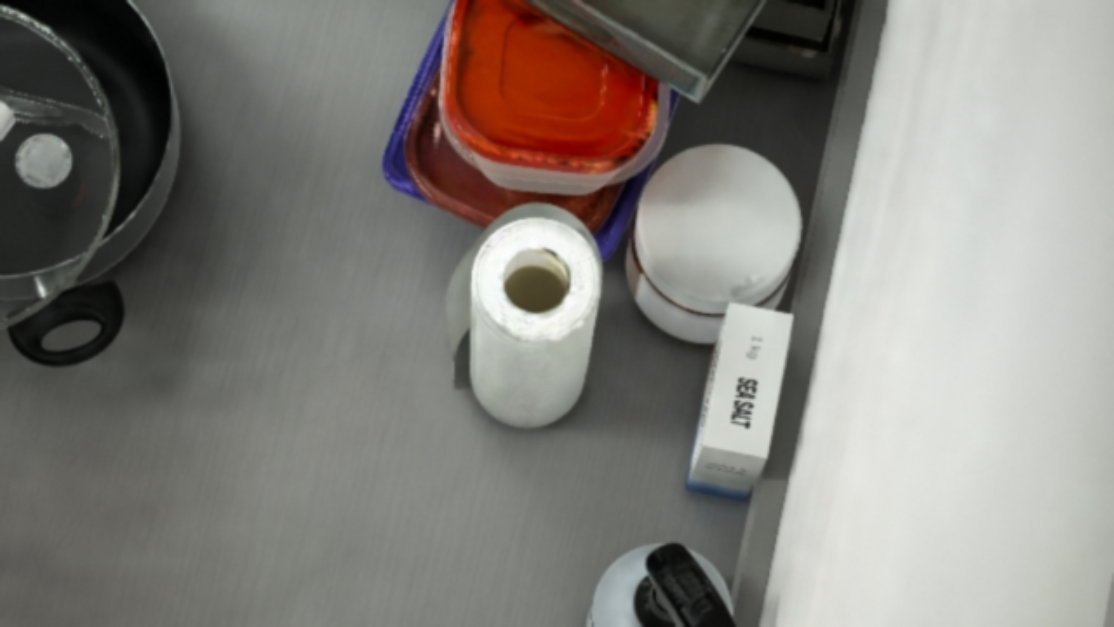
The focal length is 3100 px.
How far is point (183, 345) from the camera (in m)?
2.27
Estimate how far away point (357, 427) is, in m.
2.25
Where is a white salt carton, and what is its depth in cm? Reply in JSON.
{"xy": [761, 352], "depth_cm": 210.5}
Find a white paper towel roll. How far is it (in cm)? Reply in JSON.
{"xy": [538, 298], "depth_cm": 213.7}
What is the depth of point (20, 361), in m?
2.26
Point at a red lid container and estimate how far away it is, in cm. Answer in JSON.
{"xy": [507, 180], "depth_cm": 215.6}
